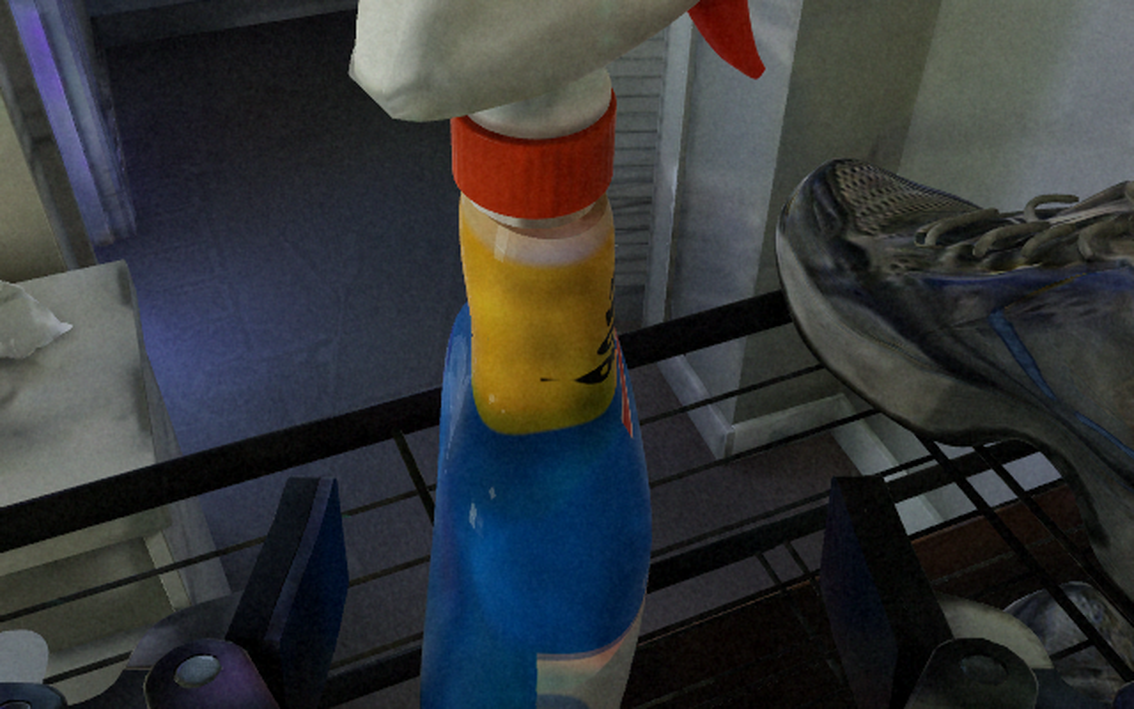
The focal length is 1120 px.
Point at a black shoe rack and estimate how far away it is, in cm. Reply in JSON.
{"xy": [38, 522], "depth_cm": 40.0}
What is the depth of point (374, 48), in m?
0.187
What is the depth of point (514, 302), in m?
0.230
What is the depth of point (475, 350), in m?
0.255
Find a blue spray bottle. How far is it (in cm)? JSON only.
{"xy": [530, 626], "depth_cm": 26.2}
